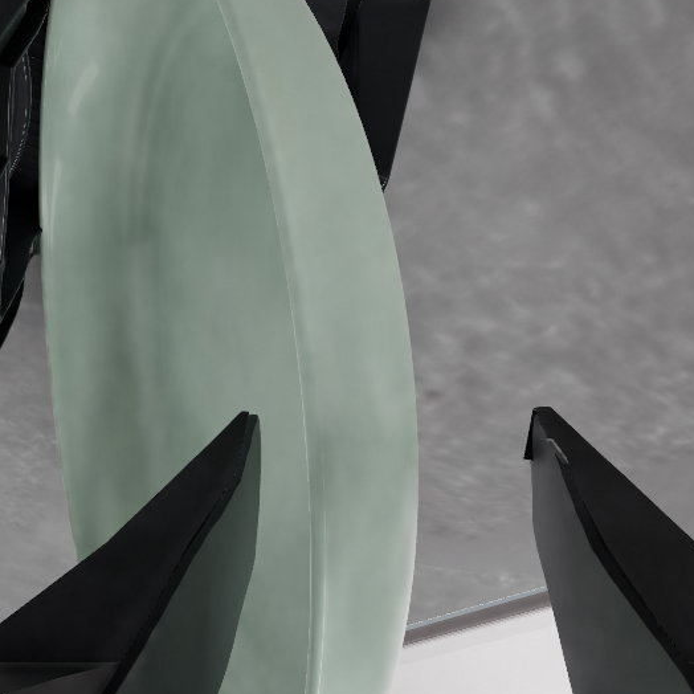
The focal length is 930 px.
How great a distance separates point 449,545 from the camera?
0.390m

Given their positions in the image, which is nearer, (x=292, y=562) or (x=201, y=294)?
(x=292, y=562)

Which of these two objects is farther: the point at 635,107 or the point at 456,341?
the point at 456,341

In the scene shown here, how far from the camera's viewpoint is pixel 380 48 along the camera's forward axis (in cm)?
19.8

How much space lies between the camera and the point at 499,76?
23.3 cm

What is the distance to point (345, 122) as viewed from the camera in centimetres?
12.4

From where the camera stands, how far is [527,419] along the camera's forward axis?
1.065 ft

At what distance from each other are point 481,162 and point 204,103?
0.265ft

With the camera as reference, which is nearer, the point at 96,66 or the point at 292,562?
the point at 292,562

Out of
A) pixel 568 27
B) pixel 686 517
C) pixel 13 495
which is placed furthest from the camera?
pixel 13 495

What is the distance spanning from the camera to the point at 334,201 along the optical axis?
0.115m

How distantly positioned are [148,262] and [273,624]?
111 millimetres

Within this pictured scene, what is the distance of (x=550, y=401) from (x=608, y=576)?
221 mm

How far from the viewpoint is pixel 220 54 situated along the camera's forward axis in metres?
0.197

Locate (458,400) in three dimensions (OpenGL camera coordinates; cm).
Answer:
(3.9, -1.9, -32.4)

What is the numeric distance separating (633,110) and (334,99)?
0.135 metres

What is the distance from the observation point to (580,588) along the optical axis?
10.9 centimetres

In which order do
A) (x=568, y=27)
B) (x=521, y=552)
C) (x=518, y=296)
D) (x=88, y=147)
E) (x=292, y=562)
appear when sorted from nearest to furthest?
(x=292, y=562), (x=568, y=27), (x=88, y=147), (x=518, y=296), (x=521, y=552)

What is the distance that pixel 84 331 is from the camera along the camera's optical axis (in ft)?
0.918

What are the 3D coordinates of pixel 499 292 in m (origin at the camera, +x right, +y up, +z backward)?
(0.047, 0.017, -0.285)

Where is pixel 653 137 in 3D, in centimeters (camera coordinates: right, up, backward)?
(8.0, 5.4, -23.8)

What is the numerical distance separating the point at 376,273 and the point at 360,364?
13 mm
